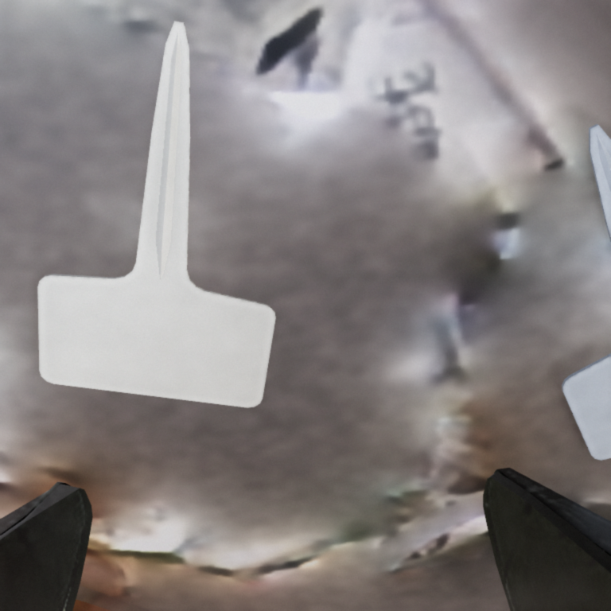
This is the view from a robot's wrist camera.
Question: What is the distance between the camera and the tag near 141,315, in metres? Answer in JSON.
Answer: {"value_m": 0.176}

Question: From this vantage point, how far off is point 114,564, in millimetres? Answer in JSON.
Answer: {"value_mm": 220}

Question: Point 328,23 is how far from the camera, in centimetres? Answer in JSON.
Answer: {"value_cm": 14.5}

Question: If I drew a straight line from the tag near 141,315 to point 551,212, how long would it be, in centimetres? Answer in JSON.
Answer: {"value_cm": 11.0}

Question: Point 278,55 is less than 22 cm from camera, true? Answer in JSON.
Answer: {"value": true}

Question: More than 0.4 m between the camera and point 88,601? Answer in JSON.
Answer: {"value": false}

